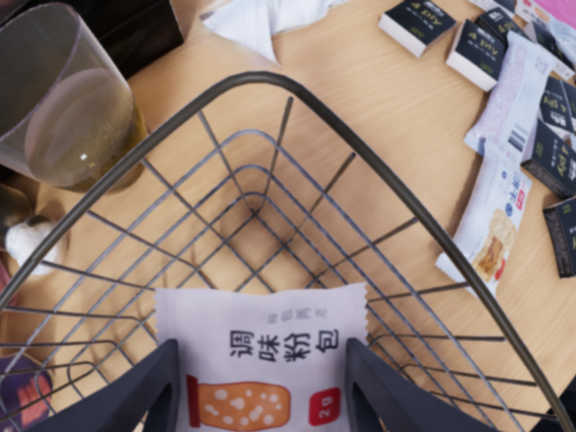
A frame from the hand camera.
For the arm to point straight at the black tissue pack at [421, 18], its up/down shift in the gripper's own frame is 160 mm up.
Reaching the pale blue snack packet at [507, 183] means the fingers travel 178 mm to the right, 36 mm up and 113 mm forward.
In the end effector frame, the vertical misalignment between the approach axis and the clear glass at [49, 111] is 81 mm up.
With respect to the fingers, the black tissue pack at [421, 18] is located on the right.
